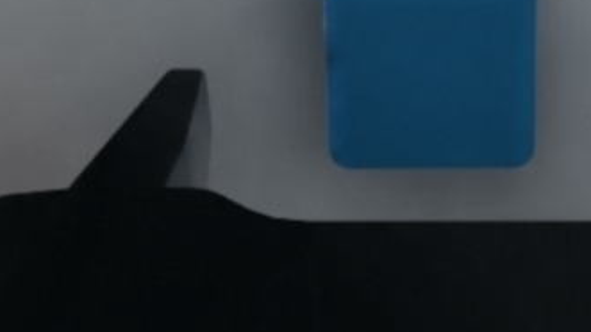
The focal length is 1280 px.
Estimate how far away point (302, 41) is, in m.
0.18
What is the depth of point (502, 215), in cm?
19.1
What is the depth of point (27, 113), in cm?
18.9
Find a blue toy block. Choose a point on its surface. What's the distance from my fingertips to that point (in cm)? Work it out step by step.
Where the fingertips would meet: at (435, 102), depth ≈ 15.0 cm
Blue toy block: at (457, 27), depth ≈ 15.6 cm
Ahead = object depth − fingertip depth = 15.6 − 15.0 = 0.6 cm
Right of the fingertips ≈ 0.3 cm
Down from the fingertips ≈ -0.9 cm
Total distance = √(ahead² + right² + down²) = √(0.6² + 0.3² + (-0.9)²) = 1.1 cm
